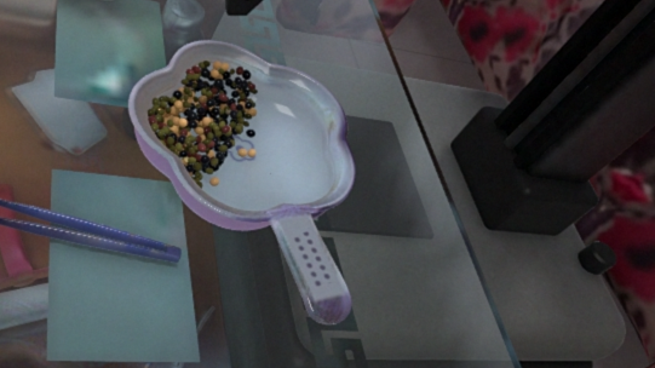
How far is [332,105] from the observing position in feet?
1.479

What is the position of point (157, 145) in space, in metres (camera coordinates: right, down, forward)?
(-0.098, -0.022, 0.361)

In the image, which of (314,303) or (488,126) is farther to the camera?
(488,126)

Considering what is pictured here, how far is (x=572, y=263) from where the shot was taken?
3.053 feet

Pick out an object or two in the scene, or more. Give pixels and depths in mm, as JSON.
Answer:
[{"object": "purple tweezers", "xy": [64, 235], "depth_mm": 323}, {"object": "mixed beans", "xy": [214, 132], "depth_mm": 421}]

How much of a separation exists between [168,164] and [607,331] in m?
0.711

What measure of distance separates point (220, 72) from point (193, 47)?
0.025m

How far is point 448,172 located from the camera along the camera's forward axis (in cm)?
94.1

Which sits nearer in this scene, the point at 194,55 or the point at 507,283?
the point at 194,55

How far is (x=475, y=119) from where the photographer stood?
36.88 inches

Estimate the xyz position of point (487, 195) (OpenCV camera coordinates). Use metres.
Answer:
(0.209, 0.017, 0.898)

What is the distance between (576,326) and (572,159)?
0.694 feet

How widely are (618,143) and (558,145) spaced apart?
0.076 metres

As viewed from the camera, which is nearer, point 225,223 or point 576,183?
point 225,223

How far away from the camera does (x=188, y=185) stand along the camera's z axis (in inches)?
13.84

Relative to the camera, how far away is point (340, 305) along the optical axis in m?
0.353

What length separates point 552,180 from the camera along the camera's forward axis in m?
0.877

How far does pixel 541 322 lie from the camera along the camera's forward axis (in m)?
0.834
